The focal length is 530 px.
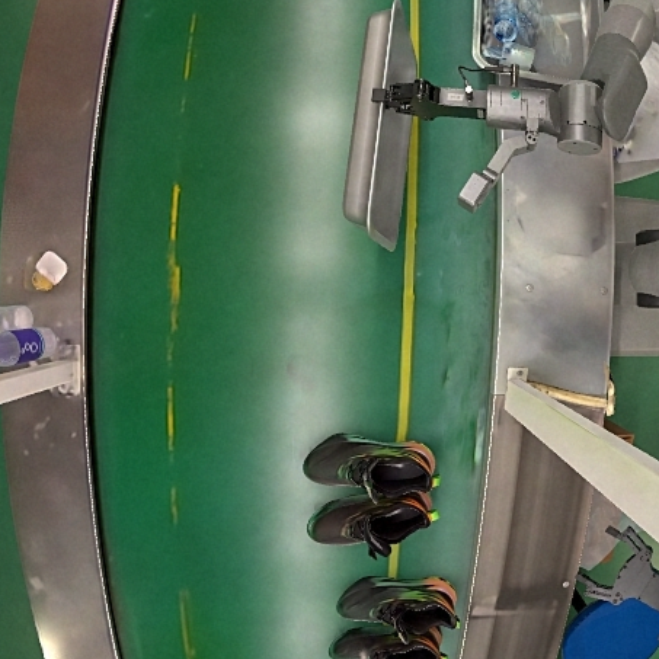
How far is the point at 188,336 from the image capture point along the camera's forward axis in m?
1.01

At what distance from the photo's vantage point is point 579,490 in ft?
3.12

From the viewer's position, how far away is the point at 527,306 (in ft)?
3.04

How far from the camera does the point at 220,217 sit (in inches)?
38.64

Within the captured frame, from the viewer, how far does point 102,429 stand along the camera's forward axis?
103.8cm

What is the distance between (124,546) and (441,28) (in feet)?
4.25

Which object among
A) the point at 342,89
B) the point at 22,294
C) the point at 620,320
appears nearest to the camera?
the point at 342,89

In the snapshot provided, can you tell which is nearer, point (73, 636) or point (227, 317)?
point (227, 317)

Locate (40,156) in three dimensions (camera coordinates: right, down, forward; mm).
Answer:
(-631, -362, 979)

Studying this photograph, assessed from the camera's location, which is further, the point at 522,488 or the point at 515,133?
the point at 522,488

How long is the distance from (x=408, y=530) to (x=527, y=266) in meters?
0.54

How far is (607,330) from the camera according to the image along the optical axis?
921 mm

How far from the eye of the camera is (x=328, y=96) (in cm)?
94.7

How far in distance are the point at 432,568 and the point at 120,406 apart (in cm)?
72.7

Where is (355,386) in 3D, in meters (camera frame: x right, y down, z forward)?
(0.049, 0.107, 0.990)

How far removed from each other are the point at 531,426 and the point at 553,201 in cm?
42.6

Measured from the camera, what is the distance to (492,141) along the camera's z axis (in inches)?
36.66
